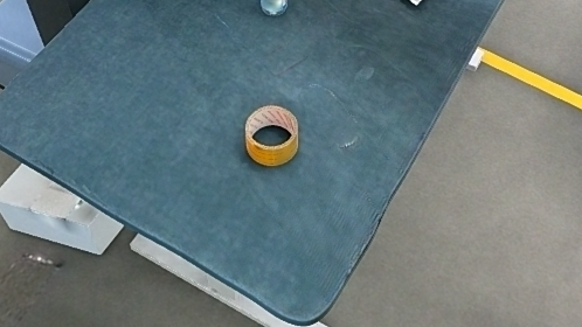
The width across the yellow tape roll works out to 0.1 m.
